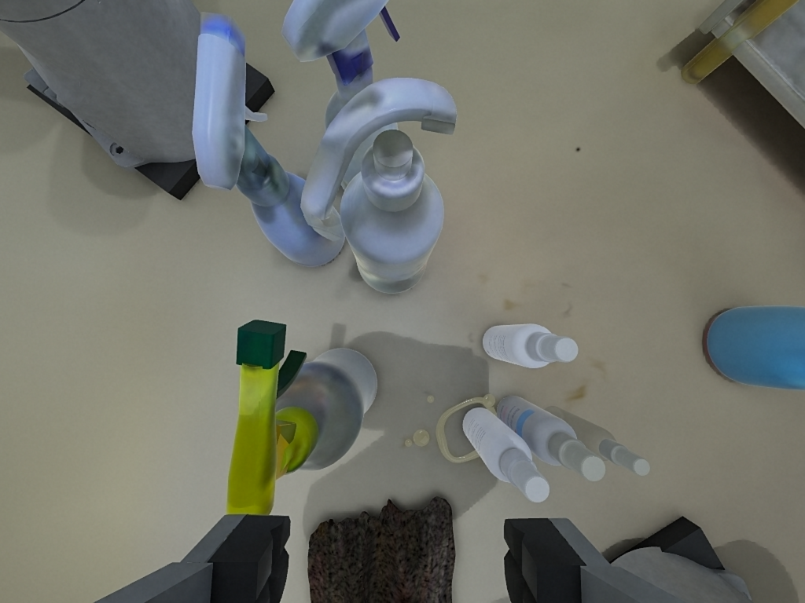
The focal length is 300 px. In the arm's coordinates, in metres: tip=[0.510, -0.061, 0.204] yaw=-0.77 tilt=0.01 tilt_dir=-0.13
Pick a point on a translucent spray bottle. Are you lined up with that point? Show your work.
Translucent spray bottle: pixel (373, 241)
Where the gripper would land: (396, 378)
Gap right in the image ~ -0.017 m
Gap up in the image ~ 0.108 m
Image right, in the arm's axes = (cos(yaw), sin(yaw)) = (cos(-0.77), sin(-0.77)) = (0.718, -0.696)
Image up, in the arm's axes = (-sin(yaw), cos(yaw)) = (0.696, 0.718)
Move = gap right * image right + gap up * image up = -0.017 * (0.718, -0.696) + 0.108 * (0.696, 0.718) = (0.063, 0.089) m
Target = tip + move = (0.510, -0.061) + (0.063, 0.089) = (0.573, 0.028) m
Length of the move = sqrt(0.063**2 + 0.089**2) = 0.109 m
Lined up (within 0.02 m)? 0.109 >= 0.02, so no
